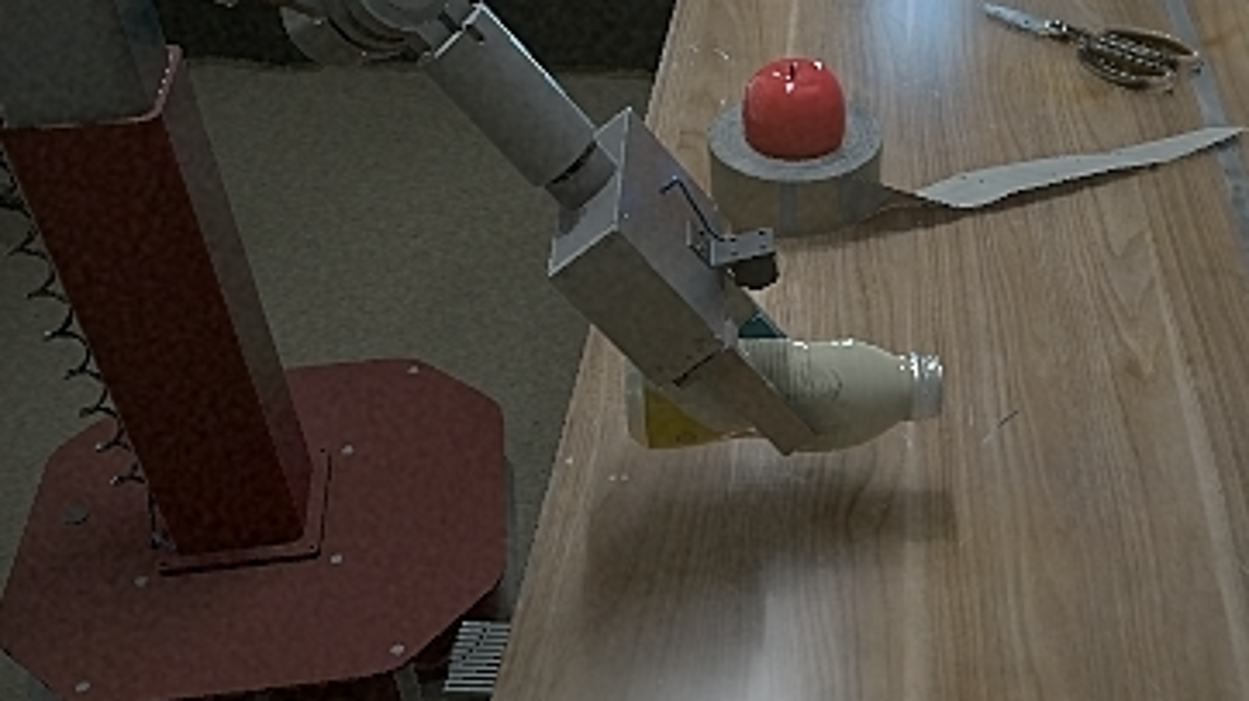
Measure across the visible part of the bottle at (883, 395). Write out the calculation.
Real size ≈ 9.3 cm
Edges: (783, 395), (945, 395)
Apparent size = 945 - 783 = 162 px
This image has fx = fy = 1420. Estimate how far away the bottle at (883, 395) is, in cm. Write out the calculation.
Depth = focal length * real size / apparent size = 1420 * 9.3 / 162 = 81.5 cm
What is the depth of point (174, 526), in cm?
151.4
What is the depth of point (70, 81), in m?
1.18
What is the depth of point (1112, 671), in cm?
74.7
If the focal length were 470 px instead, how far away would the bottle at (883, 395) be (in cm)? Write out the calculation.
Depth = focal length * real size / apparent size = 470 * 9.3 / 162 = 27.0 cm
